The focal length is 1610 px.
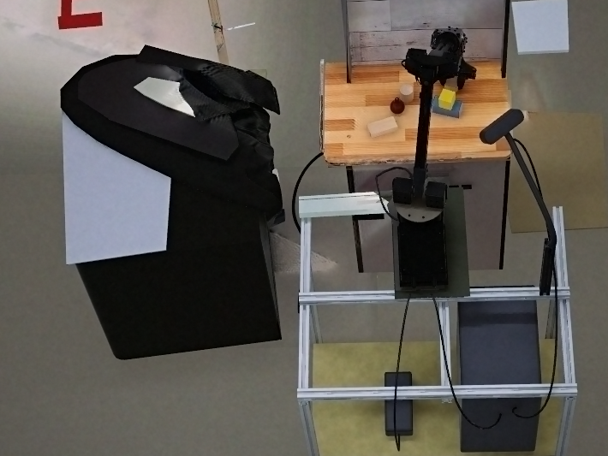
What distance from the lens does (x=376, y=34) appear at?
341.9 cm

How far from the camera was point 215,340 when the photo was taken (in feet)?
12.368

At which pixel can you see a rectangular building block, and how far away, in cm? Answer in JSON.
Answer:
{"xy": [448, 113], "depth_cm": 342.4}

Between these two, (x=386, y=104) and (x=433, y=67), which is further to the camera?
(x=386, y=104)

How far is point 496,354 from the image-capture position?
3225mm

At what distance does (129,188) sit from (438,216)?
2.277 feet

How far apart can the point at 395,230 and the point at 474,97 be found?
38.7cm

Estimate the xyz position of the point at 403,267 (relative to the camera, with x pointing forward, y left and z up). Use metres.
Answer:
(3.158, -0.196, -0.077)

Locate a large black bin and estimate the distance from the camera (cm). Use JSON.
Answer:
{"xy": [196, 282], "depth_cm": 351.1}

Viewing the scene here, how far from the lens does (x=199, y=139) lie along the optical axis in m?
3.438

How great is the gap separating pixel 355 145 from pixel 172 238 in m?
0.435

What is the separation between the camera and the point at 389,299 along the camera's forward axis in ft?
10.539

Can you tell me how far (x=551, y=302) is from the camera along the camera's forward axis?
3412 millimetres

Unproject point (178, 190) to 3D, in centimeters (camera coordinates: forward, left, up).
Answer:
(345.5, 27.0, 8.1)

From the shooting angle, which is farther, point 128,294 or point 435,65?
point 128,294

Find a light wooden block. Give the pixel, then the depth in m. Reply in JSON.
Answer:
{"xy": [384, 123], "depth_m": 3.419}

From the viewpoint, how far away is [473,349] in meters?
3.235

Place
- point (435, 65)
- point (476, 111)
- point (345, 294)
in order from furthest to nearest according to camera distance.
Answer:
point (476, 111)
point (345, 294)
point (435, 65)

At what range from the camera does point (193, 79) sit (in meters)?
3.542

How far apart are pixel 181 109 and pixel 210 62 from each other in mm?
141
